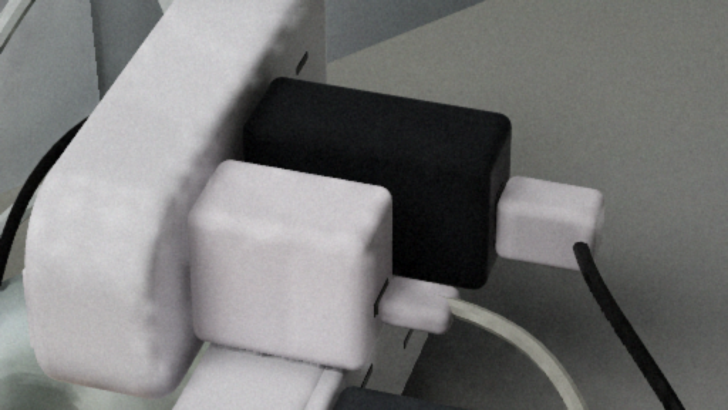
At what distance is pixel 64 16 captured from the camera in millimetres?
595

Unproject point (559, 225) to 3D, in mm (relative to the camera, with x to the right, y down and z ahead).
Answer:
(39, 4, 480)

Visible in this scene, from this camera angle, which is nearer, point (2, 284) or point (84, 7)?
point (2, 284)

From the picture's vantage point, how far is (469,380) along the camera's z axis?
54.5 centimetres

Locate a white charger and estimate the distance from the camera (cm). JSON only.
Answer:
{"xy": [275, 276], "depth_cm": 46.3}

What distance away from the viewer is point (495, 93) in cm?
63.9

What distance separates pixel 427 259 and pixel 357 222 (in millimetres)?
36

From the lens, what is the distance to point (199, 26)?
19.74 inches

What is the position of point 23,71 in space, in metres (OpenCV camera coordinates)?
(-0.085, -0.033, 0.596)

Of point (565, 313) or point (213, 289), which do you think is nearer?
point (213, 289)

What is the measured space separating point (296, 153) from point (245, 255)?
0.105 ft

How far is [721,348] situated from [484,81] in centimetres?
12.3

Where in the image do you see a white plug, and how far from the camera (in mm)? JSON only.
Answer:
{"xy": [558, 215], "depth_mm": 480}

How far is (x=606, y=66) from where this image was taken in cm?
64.9

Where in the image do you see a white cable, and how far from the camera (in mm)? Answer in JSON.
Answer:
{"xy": [515, 332], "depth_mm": 460}

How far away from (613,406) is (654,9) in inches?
6.69

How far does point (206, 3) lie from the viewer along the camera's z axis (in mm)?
509

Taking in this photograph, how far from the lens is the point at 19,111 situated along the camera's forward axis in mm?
601

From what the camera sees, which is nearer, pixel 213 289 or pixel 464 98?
pixel 213 289

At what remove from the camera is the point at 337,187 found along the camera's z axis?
1.535 feet
